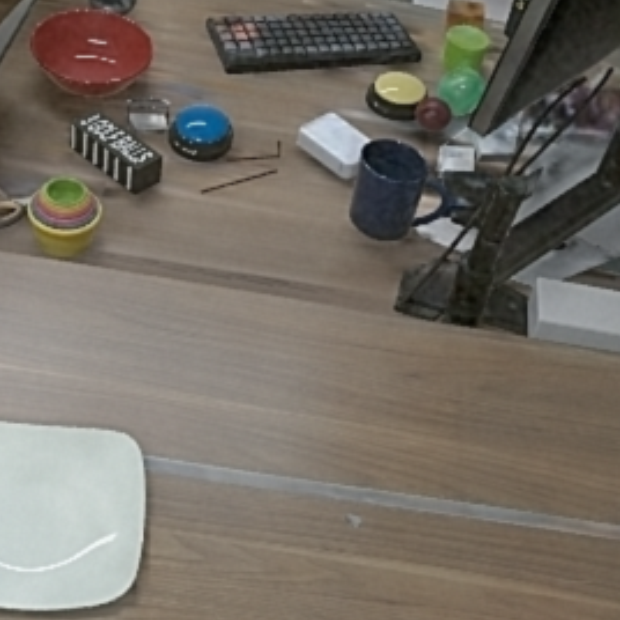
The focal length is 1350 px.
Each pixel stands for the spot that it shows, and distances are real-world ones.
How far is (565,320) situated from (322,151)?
16.01 inches

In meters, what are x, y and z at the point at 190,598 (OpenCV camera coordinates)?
(-0.110, 0.266, 1.226)

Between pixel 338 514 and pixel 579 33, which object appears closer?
pixel 338 514

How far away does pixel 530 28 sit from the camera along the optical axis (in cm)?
157.2

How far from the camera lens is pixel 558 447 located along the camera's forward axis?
143.0 centimetres

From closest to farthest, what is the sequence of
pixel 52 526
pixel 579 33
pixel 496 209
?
1. pixel 52 526
2. pixel 496 209
3. pixel 579 33

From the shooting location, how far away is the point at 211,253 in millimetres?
1636

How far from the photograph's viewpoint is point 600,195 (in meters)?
1.649

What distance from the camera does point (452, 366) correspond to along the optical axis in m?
1.490

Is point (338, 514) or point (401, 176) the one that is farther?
point (401, 176)

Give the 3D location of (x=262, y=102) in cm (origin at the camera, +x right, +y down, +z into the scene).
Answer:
(-6.6, -28.3, 186.4)

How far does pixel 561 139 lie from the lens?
74.83 inches

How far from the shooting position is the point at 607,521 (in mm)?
1369

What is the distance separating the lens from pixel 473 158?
1826 millimetres

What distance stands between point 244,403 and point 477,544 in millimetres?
281

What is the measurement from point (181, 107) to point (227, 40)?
0.151m

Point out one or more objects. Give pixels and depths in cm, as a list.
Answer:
- white plate (5, 496): 126.7 cm
- keyboard (313, 31): 196.6 cm

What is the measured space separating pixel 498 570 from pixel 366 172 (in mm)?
545
